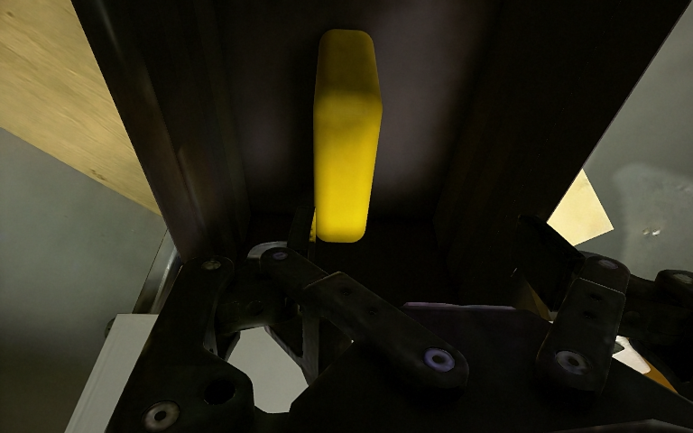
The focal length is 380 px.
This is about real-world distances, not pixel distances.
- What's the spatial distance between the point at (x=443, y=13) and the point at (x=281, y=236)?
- 378 mm
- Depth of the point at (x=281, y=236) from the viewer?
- 603 mm
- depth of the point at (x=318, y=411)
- 69 mm
